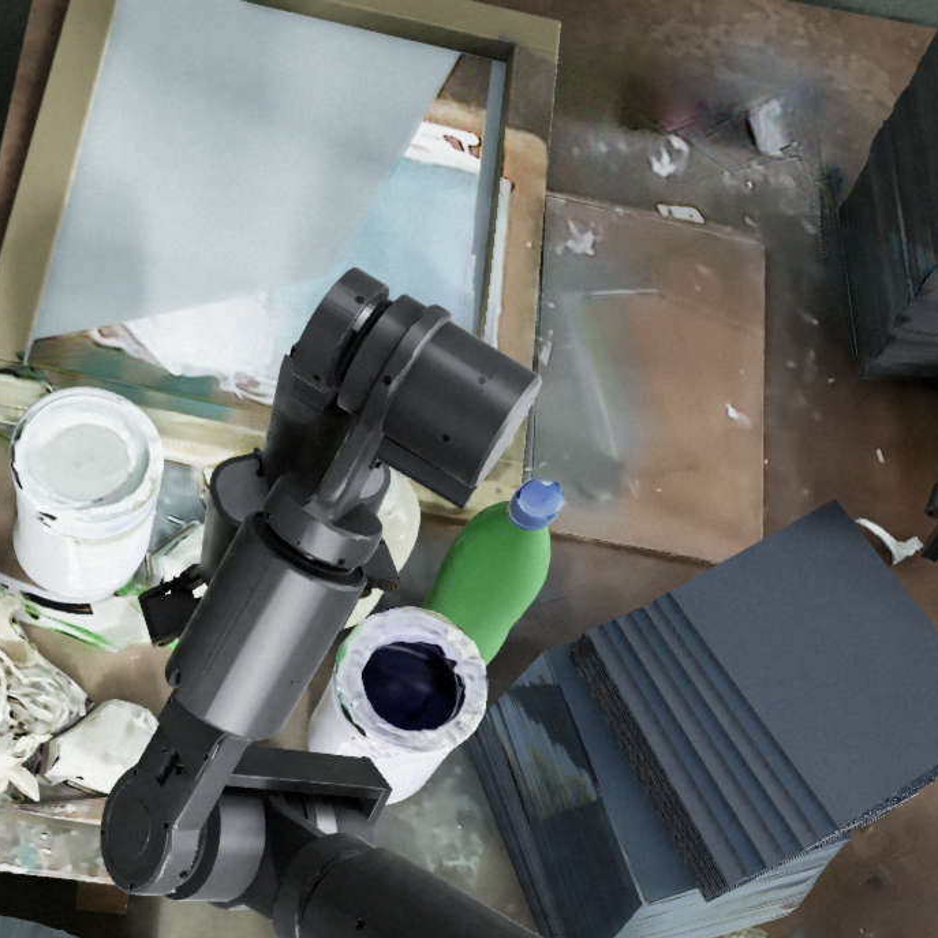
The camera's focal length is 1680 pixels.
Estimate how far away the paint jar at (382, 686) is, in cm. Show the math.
Physical size ≈ 10.8 cm
Endpoints: (337, 656), (462, 741)
Size in the image = √((462 - 337)² + (741 - 656)²) = 151 px
Distance = focal length × physical size / size in the image = 1680 × 10.8 / 151 = 120.2 cm
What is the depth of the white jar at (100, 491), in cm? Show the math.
Physical size ≈ 10.3 cm
Endpoints: (16, 491), (158, 491)
Size in the image = 158 - 16 = 142 px
Distance = focal length × physical size / size in the image = 1680 × 10.3 / 142 = 121.9 cm
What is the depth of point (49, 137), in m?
1.505
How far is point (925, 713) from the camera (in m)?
1.146
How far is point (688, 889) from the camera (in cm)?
112.8
